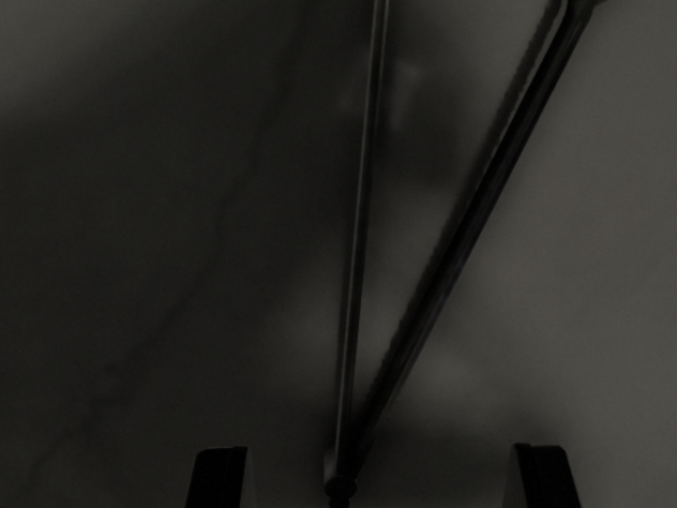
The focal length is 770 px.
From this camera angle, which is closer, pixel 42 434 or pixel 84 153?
pixel 84 153

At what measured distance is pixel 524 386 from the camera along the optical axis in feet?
0.93

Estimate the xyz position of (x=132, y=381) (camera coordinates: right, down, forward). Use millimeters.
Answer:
(-73, 45, 276)

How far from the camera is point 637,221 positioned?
0.26 meters

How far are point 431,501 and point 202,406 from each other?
0.313 feet

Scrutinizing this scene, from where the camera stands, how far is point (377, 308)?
26.9 cm

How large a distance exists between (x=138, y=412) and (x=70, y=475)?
0.123ft

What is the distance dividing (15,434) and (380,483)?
13.5 cm

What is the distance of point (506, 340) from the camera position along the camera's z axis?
275 mm

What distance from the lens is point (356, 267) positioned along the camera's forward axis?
0.789ft

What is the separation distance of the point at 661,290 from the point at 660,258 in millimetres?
12

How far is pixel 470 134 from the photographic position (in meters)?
0.25

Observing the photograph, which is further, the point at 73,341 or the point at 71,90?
the point at 73,341

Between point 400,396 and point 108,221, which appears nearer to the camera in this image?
point 108,221

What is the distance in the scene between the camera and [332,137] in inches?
9.79

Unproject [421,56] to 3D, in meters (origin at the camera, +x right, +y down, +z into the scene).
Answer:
(0.026, -0.062, 0.241)

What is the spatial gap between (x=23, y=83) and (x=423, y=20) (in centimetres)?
12.5

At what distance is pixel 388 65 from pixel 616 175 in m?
0.09

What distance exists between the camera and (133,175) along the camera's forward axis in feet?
0.82

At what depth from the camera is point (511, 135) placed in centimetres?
23.9

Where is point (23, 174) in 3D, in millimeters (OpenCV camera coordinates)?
(-101, -26, 250)
